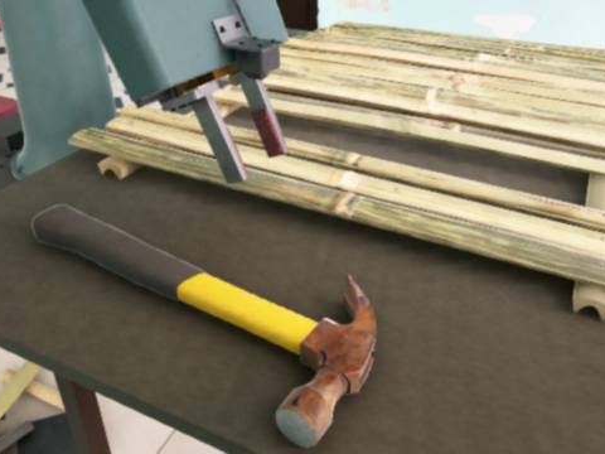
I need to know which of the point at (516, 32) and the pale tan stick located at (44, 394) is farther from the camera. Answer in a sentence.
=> Of the point at (516, 32) and the pale tan stick located at (44, 394), the more distant from the viewpoint is the point at (516, 32).
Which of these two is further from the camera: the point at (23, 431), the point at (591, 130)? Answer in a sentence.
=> Comparing how far the point at (23, 431) and the point at (591, 130) are from the camera, the farther is the point at (23, 431).
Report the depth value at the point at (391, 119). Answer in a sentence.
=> The distance from the camera to the point at (391, 119) is 67.1 centimeters.
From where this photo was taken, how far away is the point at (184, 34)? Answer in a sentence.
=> The image puts the point at (184, 34) at a depth of 38.0 centimeters.
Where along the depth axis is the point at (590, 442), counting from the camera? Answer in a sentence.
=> The camera is separated from the point at (590, 442) by 33.1 centimeters.
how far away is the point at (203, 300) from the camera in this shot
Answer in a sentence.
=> The point at (203, 300) has a depth from the camera of 40.0 centimeters.
